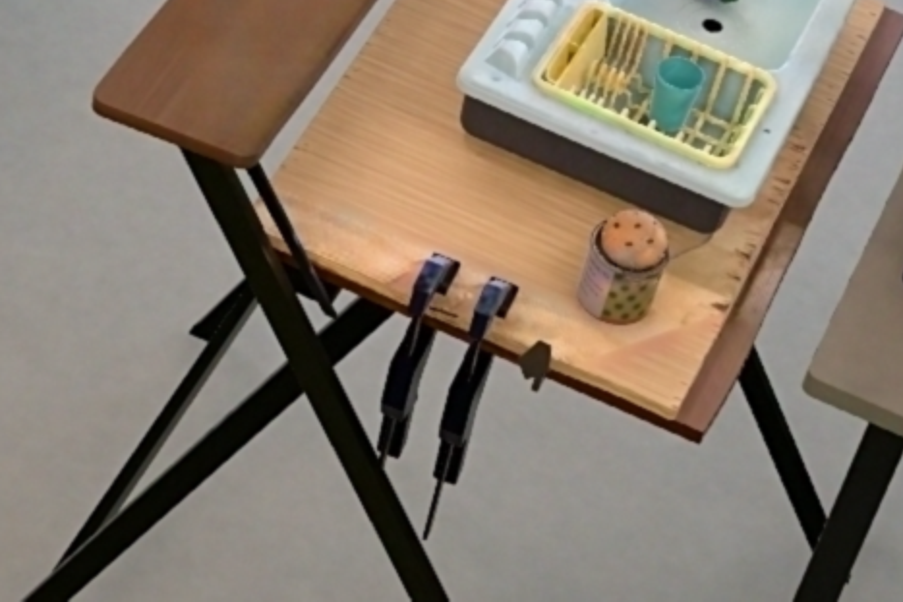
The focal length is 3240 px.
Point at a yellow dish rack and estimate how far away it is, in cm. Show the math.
Location: (579, 33)
Endpoints: (553, 39), (755, 126)
Span in pixels = √((755 − 553)² + (126 − 39)²) = 220 px
Actual span ≈ 18.4 cm
Depth = focal length × actual span / span in pixels = 3240 × 18.4 / 220 = 271.0 cm
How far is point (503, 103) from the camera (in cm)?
266.6
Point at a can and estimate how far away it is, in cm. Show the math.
Location: (629, 308)
Endpoints: (580, 277), (653, 300)
Span in pixels = √((653 − 580)² + (300 − 277)²) = 77 px
Actual span ≈ 6.1 cm
Depth = focal length × actual span / span in pixels = 3240 × 6.1 / 77 = 256.7 cm
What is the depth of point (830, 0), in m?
2.824
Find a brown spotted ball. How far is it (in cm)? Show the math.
Location: (646, 239)
Endpoints: (601, 235), (666, 244)
Span in pixels = √((666 − 601)² + (244 − 235)²) = 66 px
Actual span ≈ 5.2 cm
Depth = focal length × actual span / span in pixels = 3240 × 5.2 / 66 = 255.3 cm
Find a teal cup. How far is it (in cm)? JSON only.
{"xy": [683, 78], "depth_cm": 273.2}
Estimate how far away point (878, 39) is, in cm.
294.9
